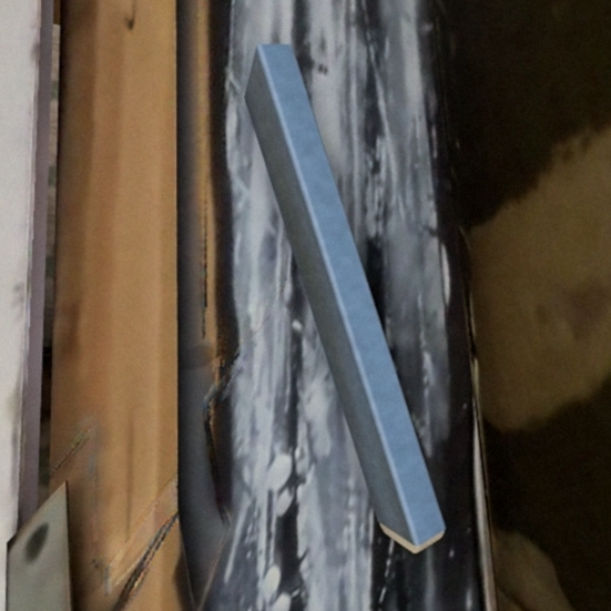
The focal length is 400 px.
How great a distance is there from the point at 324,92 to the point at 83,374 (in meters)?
0.181

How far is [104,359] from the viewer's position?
15.3 centimetres

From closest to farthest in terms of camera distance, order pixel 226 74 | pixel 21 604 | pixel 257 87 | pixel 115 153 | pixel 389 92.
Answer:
pixel 21 604 < pixel 115 153 < pixel 257 87 < pixel 226 74 < pixel 389 92

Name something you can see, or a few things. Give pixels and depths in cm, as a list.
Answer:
- wooden strip (112, 296): 15.8 cm
- blue rectangular bar (282, 110): 17.5 cm

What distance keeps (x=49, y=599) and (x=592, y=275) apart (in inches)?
8.96

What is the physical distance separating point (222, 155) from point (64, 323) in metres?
0.102

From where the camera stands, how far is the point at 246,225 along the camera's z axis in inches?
7.79

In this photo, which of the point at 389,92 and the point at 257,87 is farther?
the point at 389,92

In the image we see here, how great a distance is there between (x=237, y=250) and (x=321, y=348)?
0.200 feet

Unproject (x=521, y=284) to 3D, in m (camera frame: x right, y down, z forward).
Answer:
(0.113, -0.010, 0.196)

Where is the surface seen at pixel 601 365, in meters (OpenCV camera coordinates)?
(0.125, 0.025, 0.155)

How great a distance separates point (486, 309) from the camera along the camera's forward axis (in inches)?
8.67

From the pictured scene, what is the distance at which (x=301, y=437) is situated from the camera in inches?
7.32

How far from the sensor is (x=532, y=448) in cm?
18.7

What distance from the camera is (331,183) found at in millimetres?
176

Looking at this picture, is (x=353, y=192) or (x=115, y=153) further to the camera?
(x=353, y=192)

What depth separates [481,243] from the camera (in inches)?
8.85

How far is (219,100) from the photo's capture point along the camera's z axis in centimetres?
20.6
